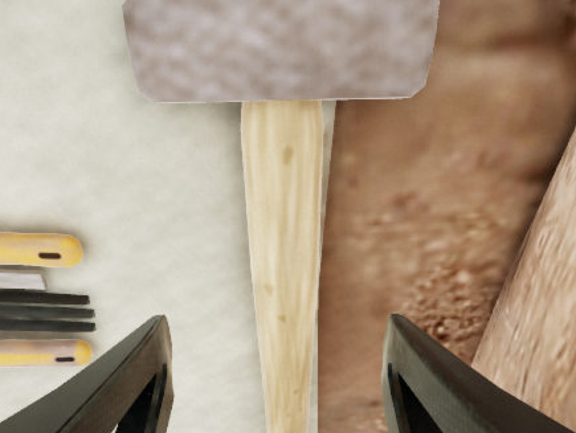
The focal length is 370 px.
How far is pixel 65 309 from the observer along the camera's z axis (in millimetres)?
204

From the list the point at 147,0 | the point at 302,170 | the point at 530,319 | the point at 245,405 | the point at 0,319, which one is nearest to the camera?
the point at 147,0

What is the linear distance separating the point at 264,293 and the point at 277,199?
5.2cm

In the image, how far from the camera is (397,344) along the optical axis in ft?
0.282

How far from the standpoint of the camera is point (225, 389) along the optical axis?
0.238 meters

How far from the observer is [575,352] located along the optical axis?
13.4 centimetres

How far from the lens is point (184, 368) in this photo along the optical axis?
0.229m

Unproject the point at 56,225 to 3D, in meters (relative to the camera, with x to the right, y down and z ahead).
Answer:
(-0.117, 0.005, 0.183)

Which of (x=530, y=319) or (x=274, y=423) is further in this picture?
(x=274, y=423)

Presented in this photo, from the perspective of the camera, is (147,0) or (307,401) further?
(307,401)

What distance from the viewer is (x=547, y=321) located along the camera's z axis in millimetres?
157

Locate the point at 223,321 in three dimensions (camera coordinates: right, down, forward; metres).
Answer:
(-0.038, 0.062, 0.214)

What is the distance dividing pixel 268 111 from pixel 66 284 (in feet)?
0.500

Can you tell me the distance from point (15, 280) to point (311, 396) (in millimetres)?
190

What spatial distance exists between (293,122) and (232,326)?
0.133m

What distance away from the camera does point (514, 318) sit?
192mm

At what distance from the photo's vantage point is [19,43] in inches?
5.72
